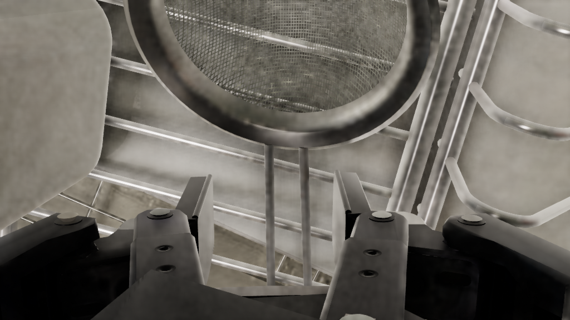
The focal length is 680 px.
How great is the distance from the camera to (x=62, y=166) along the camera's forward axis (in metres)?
0.19

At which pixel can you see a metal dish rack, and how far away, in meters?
[471,84], 0.189 meters

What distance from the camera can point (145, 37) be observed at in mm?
177

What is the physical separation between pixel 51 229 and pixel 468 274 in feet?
0.28

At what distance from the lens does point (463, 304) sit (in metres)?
0.14

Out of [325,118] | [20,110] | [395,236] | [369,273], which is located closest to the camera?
[369,273]

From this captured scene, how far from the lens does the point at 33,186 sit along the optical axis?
0.18 metres

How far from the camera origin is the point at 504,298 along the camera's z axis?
14.2cm

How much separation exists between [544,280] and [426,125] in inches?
3.34

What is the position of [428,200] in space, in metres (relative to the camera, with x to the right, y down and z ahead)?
(0.044, 0.012, 0.205)

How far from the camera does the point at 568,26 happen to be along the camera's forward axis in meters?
0.15

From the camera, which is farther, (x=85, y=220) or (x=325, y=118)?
(x=325, y=118)

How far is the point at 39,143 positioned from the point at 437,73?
11.1 centimetres

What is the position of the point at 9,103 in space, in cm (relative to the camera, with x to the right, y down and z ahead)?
(-6.6, -1.3, 16.1)

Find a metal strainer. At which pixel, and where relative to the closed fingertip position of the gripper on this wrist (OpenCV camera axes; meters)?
[190,80], offset (-0.023, -0.036, -0.010)

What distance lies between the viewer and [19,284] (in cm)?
12.7

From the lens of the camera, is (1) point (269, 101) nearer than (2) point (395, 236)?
No

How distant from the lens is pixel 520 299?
126 mm
